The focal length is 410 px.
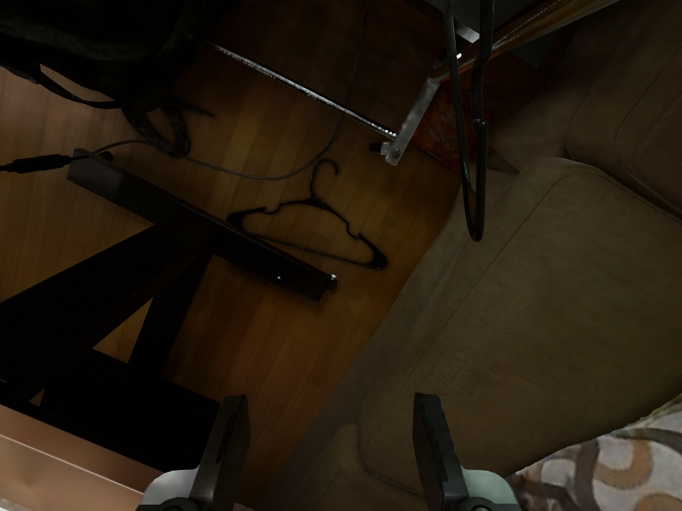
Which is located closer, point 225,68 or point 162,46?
point 162,46

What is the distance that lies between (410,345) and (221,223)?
1.692 feet

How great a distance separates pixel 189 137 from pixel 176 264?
14.99 inches

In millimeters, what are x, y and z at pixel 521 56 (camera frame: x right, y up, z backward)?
(199, 219, -449)

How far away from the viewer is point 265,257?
0.940 meters

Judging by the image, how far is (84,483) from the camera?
328 millimetres

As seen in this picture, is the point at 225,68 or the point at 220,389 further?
the point at 220,389

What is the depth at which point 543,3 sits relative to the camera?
25.6 centimetres

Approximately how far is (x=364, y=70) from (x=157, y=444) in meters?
1.007

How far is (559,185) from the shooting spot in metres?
0.500

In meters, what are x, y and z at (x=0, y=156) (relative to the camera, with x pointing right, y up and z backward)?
(-0.836, 0.243, -1.004)

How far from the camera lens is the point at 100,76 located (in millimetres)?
763

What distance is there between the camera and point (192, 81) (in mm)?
914

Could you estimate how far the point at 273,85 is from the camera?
2.964 ft

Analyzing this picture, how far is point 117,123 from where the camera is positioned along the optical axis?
956 millimetres

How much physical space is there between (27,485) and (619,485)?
2.087ft

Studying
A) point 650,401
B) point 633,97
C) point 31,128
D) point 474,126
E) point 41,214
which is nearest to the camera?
point 474,126
